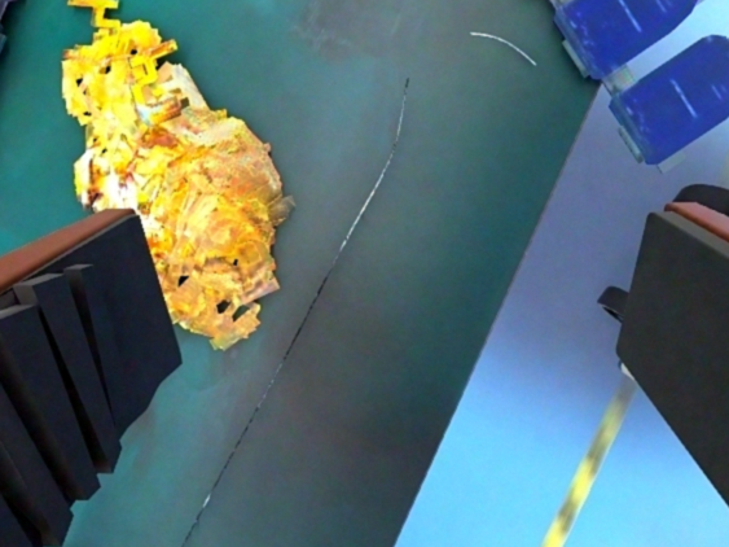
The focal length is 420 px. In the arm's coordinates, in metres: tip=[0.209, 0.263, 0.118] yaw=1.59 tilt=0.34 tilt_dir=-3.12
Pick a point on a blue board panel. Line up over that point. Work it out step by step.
Blue board panel: at (605, 14)
Going straight down, the gripper lands at: (399, 238)
Error right in the image ~ 0.085 m
Error up in the image ~ 0.090 m
Image right, in the arm's axes = (cos(yaw), sin(yaw)) = (cos(1.59), sin(1.59)) = (-0.019, 1.000)
Image up, in the arm's axes = (-sin(yaw), cos(yaw)) = (-1.000, -0.019)
Move = error right * image right + error up * image up = 0.085 * (-0.019, 1.000) + 0.090 * (-1.000, -0.019) = (-0.092, 0.083) m
Goal = tip + move = (0.209, 0.263) + (-0.092, 0.083) = (0.117, 0.346) m
Distance to move = sqrt((-0.092)**2 + 0.083**2) = 0.124 m
Already lined up (within 0.02 m)? 0.124 >= 0.02, so no
